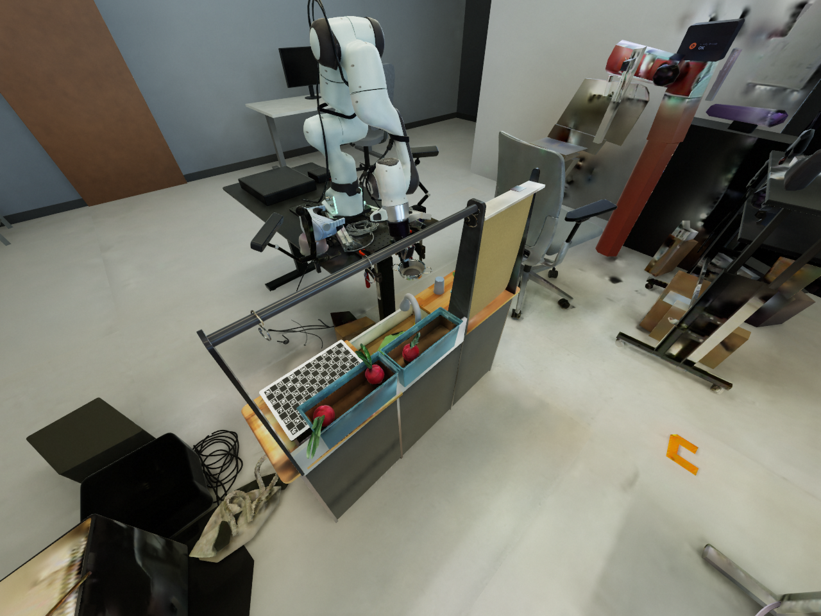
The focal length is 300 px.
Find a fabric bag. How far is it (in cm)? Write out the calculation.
Pixel: (263, 496)
Opposite edges: (222, 501), (259, 528)
Span in the image = sqrt((259 - 222)^2 + (528 - 501)^2) = 46 px
Actual span ≈ 18.4 cm
Depth = focal length * actual span / span in the image = 300 * 18.4 / 46 = 120.0 cm
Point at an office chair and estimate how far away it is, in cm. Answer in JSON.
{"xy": [520, 155], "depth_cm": 144.2}
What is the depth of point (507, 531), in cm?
116.8
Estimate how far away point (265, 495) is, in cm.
120.4
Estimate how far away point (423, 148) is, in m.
1.30
